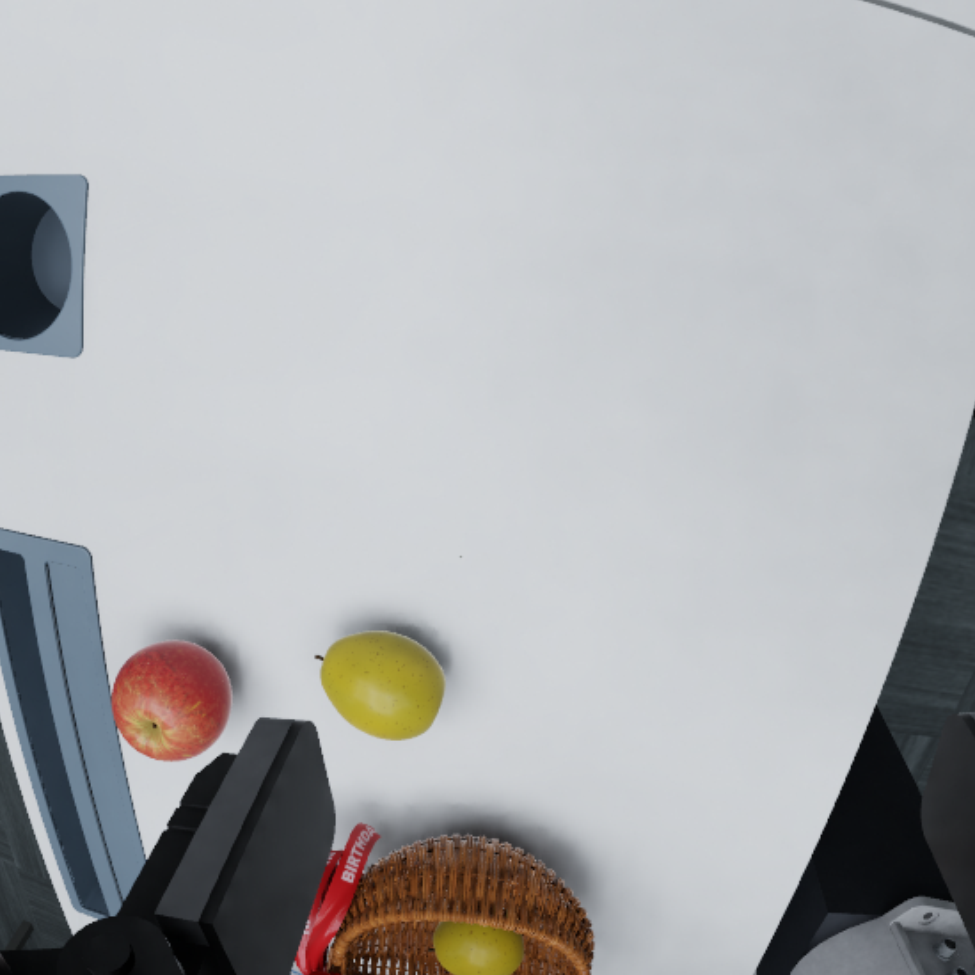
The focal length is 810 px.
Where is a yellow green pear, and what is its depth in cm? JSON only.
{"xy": [407, 693], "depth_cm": 39.5}
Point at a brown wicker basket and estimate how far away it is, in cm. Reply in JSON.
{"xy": [427, 881], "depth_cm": 41.3}
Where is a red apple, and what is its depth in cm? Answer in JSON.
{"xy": [174, 702], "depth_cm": 38.8}
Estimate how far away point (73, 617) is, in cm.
44.3
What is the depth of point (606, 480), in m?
0.406
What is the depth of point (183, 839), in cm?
7.9
